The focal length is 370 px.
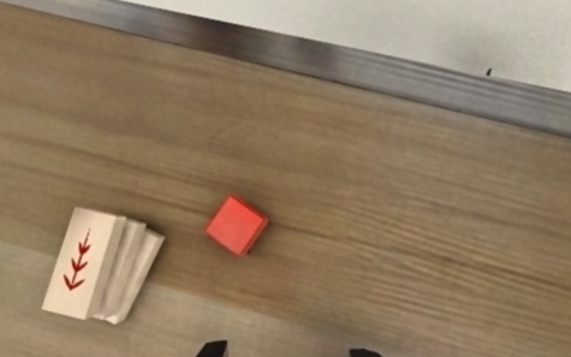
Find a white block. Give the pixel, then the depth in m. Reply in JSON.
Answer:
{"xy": [78, 249], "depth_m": 0.227}

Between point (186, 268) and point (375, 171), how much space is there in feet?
0.500

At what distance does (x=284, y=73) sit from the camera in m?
0.282

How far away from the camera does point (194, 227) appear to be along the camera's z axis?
26.9 cm

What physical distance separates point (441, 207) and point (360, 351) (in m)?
0.138

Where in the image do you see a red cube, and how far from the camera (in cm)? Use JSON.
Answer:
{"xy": [244, 224], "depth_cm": 24.0}

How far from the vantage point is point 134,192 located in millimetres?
274

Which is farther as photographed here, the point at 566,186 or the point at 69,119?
the point at 69,119

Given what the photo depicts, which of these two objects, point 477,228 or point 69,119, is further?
point 69,119

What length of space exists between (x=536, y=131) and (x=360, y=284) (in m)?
0.174

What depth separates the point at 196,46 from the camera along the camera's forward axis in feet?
0.925

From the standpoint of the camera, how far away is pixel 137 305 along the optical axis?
264 millimetres

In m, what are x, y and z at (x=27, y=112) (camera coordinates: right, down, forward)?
(-0.200, -0.052, 0.286)

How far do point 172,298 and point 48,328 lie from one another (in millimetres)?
87

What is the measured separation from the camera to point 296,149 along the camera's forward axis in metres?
0.274

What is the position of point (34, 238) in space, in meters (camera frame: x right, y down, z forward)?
(-0.181, 0.043, 0.273)

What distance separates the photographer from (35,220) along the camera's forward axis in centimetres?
27.5

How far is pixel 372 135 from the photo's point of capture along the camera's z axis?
10.73 inches
